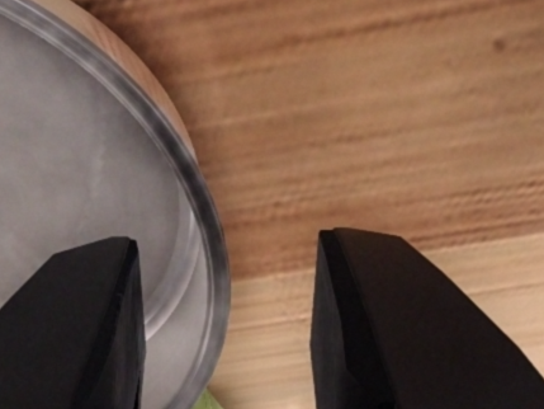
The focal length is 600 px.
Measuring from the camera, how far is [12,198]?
0.366 feet

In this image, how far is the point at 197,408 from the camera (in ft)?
0.45

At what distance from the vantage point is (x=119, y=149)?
0.11 m

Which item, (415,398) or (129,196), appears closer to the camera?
(415,398)

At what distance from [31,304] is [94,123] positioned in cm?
4.4

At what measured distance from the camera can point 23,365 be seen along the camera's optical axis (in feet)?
0.19

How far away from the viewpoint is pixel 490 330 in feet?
0.21

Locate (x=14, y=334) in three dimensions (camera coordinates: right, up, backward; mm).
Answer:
(-28, -14, -63)

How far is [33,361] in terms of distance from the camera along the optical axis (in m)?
0.06

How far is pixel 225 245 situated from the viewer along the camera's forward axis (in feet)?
0.28

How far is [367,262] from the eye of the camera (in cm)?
7.5

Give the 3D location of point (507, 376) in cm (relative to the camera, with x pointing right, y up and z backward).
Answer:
(2.1, -1.6, -5.7)

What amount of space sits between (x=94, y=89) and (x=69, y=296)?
0.04 meters

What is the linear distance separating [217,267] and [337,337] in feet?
0.09

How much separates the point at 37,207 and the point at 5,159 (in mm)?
11

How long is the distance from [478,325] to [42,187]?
0.08 metres

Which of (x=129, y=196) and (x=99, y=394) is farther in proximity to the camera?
(x=129, y=196)

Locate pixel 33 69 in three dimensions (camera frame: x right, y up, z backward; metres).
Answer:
(-0.040, 0.023, -0.099)

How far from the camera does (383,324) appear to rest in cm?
6.3

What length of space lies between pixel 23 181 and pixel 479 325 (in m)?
0.08
